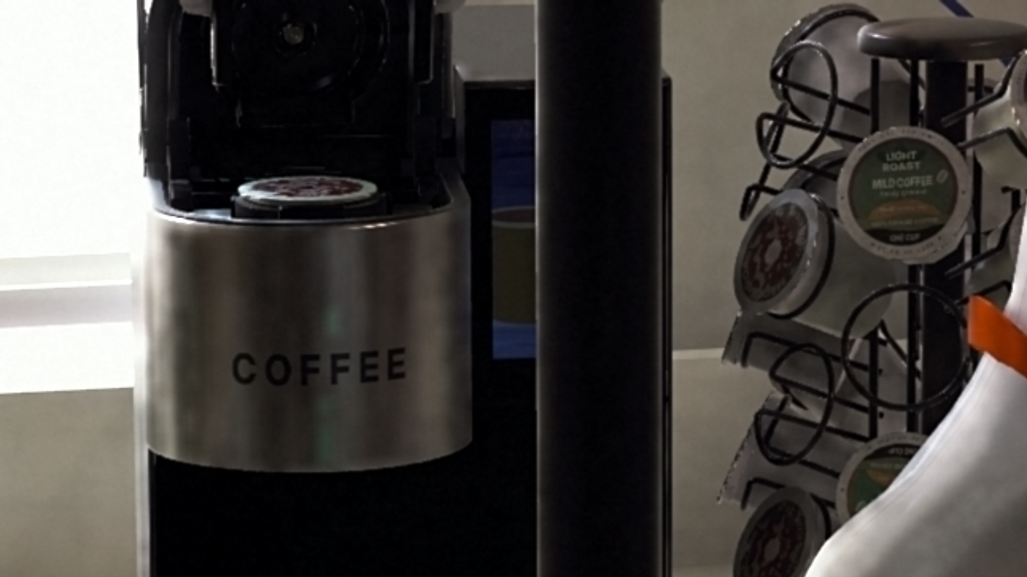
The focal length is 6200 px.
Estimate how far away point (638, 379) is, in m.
1.329
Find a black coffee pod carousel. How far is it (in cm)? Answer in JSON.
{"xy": [945, 298], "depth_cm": 231.6}
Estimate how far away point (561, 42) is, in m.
1.313
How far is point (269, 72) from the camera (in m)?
2.325
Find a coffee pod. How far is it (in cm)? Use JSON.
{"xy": [792, 240], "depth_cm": 233.3}
